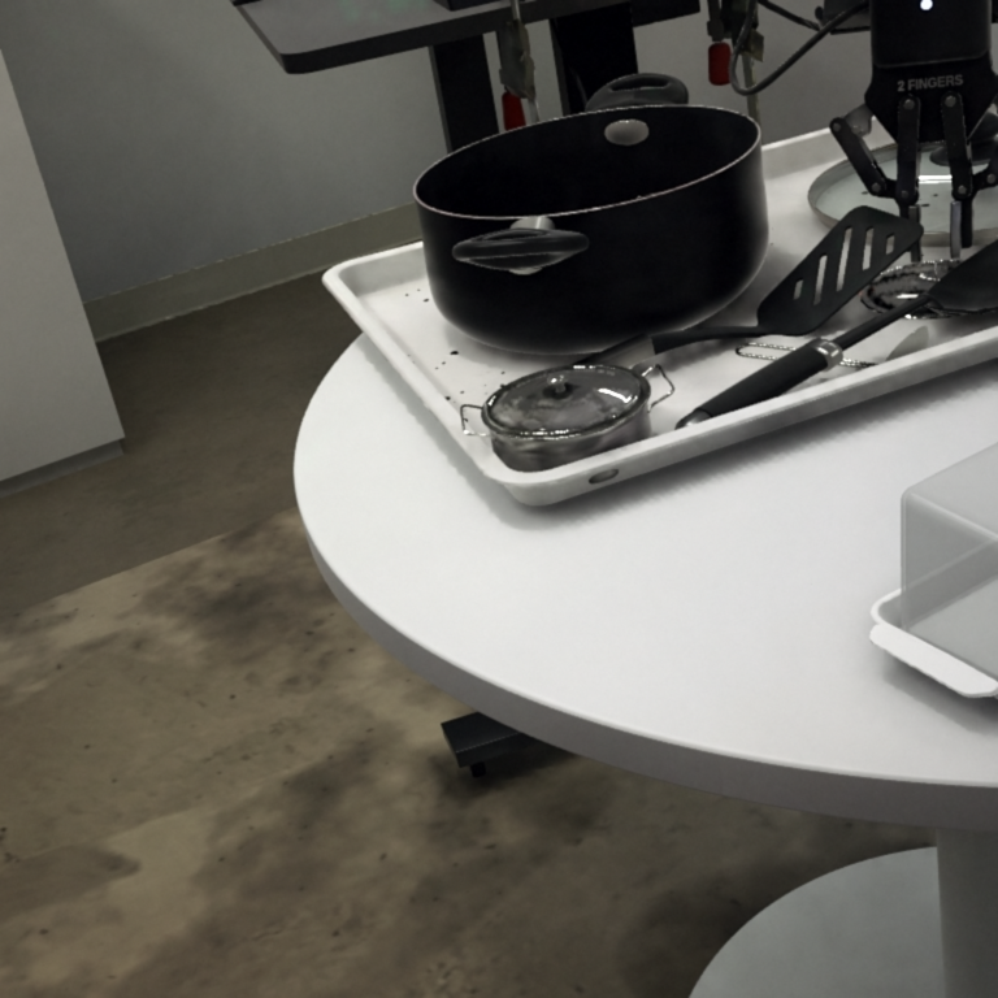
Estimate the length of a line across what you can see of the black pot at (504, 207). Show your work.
True span ≈ 23.4 cm
Edges: (425, 262), (763, 174)
Apparent span = sqrt((763 - 425)^2 + (262 - 174)^2) = 349 px
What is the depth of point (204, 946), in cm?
159.0
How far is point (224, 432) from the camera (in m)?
2.78
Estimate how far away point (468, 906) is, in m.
1.58
